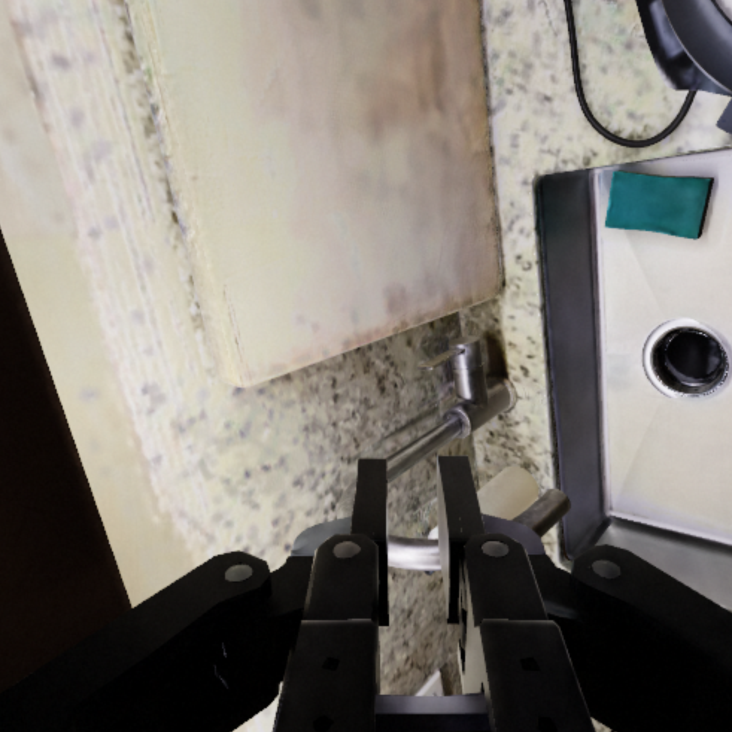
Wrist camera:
Check whether the cutting board at [313, 209] lies at a greater depth than the green sponge at [677, 196].
A. No B. Yes
Answer:
A.
Next, the distance between the cutting board at [313, 209] and the green sponge at [677, 196].
A. 23.7cm B. 44.1cm C. 82.1cm
Answer:
B.
I'm trying to figure out if pixel [452, 11] or pixel [659, 239] is closer to the camera. Which?
A. pixel [659, 239] B. pixel [452, 11]
Answer:
B.
Now determine: the faucet at [492, 398] or pixel [248, 14], which is farther from the camera?
A. pixel [248, 14] B. the faucet at [492, 398]
Answer:
B.
